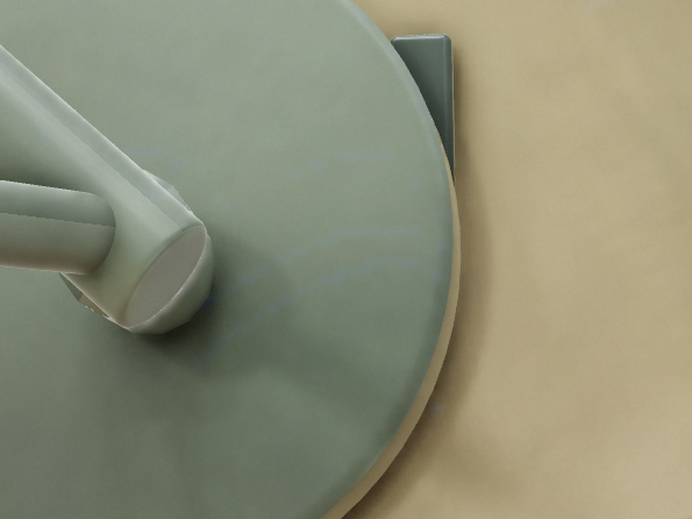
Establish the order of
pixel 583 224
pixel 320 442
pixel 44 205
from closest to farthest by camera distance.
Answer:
pixel 44 205, pixel 320 442, pixel 583 224

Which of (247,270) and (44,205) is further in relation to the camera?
(247,270)

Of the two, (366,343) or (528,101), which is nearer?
(366,343)

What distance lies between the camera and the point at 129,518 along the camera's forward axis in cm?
67.2

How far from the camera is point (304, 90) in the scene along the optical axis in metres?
0.69

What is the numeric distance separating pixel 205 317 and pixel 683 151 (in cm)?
16.0

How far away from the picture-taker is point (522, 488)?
0.69m

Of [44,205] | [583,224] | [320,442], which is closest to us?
[44,205]

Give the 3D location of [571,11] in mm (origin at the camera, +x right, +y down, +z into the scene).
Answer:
(72, -79, 728)

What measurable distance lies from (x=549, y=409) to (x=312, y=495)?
0.08 m

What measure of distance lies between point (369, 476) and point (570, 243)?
10.0 cm

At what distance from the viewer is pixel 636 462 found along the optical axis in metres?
0.69

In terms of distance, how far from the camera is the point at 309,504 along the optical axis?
66.5 cm

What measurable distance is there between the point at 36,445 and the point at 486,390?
0.14 m

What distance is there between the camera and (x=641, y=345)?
0.70 m

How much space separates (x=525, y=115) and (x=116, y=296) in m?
0.46

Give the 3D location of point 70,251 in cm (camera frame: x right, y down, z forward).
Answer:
(-3.2, -0.1, 26.7)

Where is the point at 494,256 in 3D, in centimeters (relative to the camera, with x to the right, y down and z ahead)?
(4.7, -0.1, 71.2)

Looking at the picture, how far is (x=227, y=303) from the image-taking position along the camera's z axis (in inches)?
26.80

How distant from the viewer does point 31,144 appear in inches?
10.85

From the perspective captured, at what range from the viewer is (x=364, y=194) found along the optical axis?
0.68m

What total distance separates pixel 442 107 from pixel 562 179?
0.144 ft

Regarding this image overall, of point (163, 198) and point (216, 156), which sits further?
point (216, 156)
